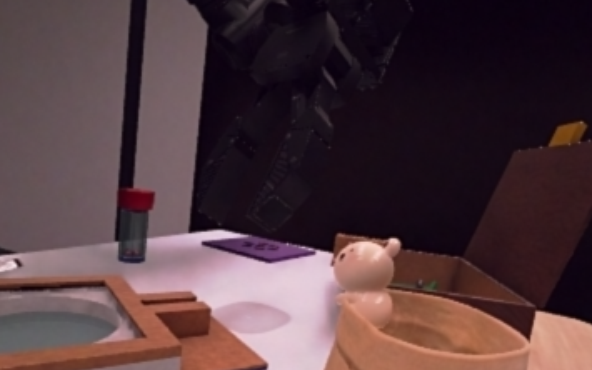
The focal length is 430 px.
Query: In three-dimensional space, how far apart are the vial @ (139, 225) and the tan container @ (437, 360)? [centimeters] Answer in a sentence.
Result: It comes to 41.1 centimeters.
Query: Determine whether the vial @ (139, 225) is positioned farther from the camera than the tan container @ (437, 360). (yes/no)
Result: Yes.
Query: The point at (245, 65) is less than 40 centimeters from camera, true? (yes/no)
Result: No.
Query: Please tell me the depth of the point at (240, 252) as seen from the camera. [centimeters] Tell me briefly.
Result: Looks like 59.6 centimeters.
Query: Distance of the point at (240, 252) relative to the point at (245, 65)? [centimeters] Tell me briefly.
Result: ~31.2 centimeters
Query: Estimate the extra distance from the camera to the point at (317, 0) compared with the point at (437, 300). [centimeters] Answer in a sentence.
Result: That's about 15.7 centimeters.
